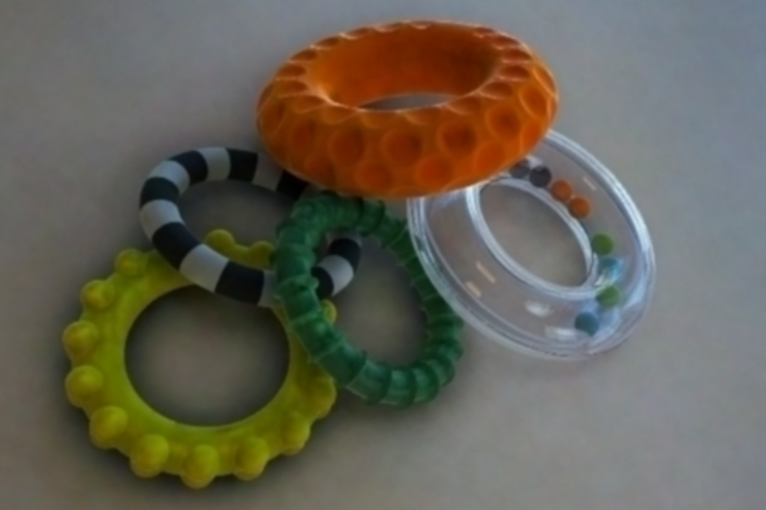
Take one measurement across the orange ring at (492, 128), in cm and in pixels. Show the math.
Physical span ≈ 8.4 cm
Edge pixels: (256, 109), (557, 109)
Span in the image = 557 − 256 = 301 px
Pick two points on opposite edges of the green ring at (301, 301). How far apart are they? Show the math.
Physical span ≈ 6.0 cm
Edge pixels: (304, 198), (416, 401)
Span in the image = √((416 − 304)² + (401 − 198)²) = 232 px
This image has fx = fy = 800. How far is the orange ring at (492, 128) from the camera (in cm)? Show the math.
Depth = focal length × physical span / span in the image = 800 × 8.4 / 301 = 22.3 cm
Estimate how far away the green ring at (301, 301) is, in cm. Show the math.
Depth = focal length × physical span / span in the image = 800 × 6.0 / 232 = 20.7 cm
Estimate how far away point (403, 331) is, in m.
0.231
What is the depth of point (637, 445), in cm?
23.8
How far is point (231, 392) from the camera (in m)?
0.206
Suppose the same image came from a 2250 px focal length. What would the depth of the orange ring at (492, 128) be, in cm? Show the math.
Depth = focal length × physical span / span in the image = 2250 × 8.4 / 301 = 62.8 cm
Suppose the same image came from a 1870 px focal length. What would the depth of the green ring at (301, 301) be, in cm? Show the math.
Depth = focal length × physical span / span in the image = 1870 × 6.0 / 232 = 48.4 cm
